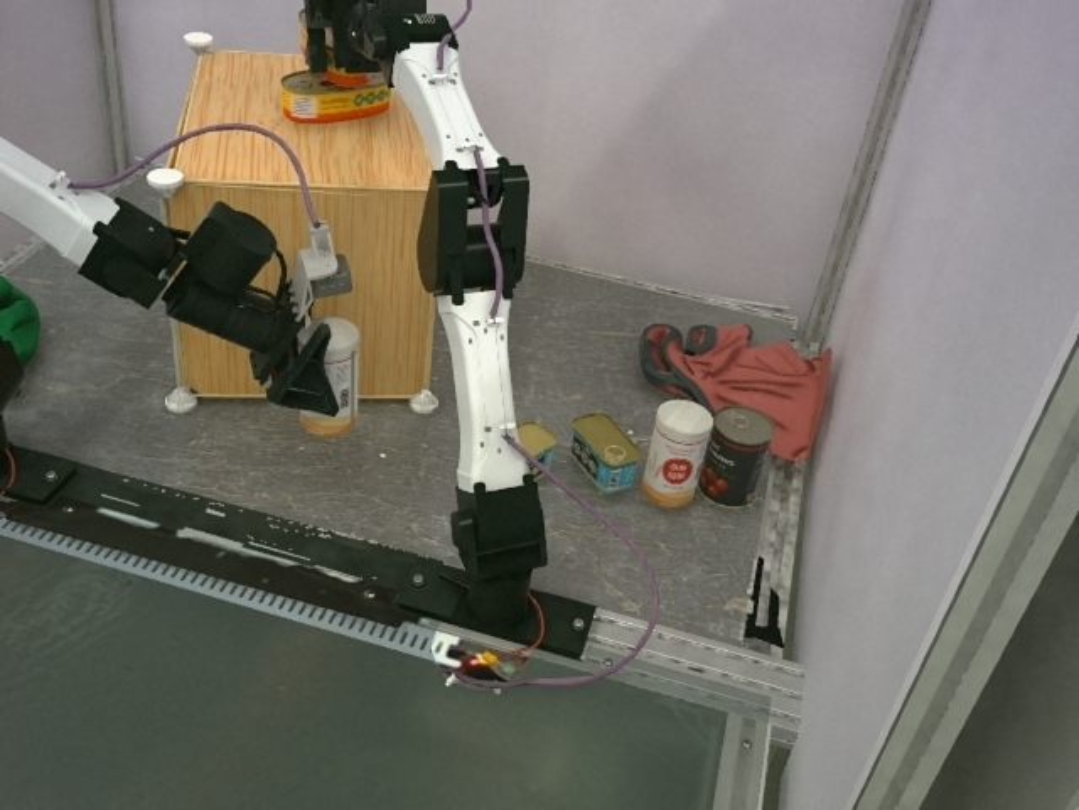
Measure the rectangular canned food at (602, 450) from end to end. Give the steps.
Real size ≈ 10.8 cm
Endpoints: (574, 418), (631, 482)
Size in pixels = sqrt((631 - 574)^2 + (482 - 418)^2) = 86 px
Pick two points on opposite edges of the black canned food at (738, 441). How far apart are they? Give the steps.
Real size ≈ 12.6 cm
Endpoints: (719, 506), (749, 406)
Size in pixels = sqrt((749 - 719)^2 + (506 - 406)^2) = 104 px
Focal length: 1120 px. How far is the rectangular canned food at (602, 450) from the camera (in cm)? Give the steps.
Depth = focal length * real size / size in pixels = 1120 * 10.8 / 86 = 140.7 cm
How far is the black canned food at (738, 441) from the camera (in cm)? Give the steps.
Depth = focal length * real size / size in pixels = 1120 * 12.6 / 104 = 135.7 cm
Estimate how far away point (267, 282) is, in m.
1.32
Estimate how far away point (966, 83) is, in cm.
105.1
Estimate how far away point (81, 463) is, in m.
1.30
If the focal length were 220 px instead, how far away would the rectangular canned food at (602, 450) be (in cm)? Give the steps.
Depth = focal length * real size / size in pixels = 220 * 10.8 / 86 = 27.6 cm
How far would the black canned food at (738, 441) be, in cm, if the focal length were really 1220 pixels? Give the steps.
Depth = focal length * real size / size in pixels = 1220 * 12.6 / 104 = 147.8 cm
